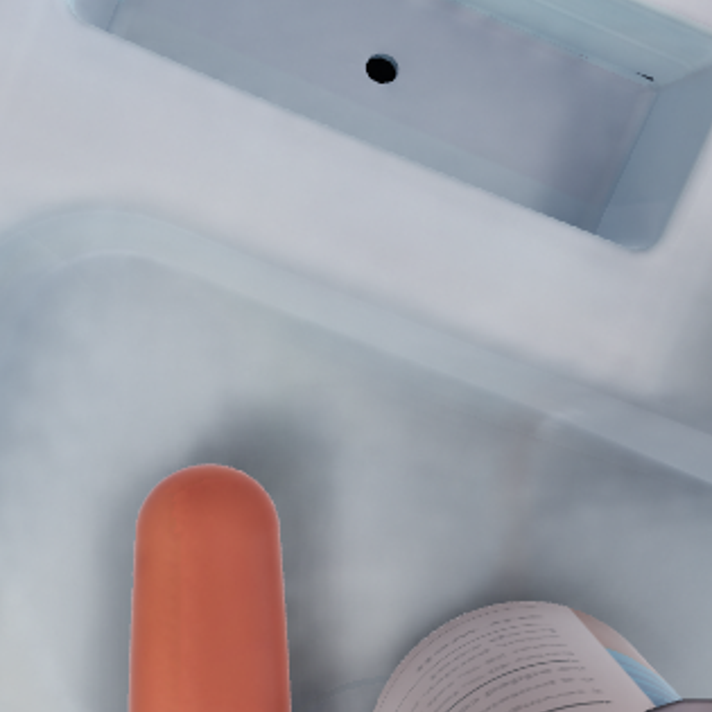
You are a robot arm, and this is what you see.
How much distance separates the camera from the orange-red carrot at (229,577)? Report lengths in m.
0.22

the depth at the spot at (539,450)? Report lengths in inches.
10

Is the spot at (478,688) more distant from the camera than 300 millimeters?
no

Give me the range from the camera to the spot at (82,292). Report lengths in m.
0.23

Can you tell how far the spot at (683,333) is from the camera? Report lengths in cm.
19

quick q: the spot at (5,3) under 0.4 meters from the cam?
yes

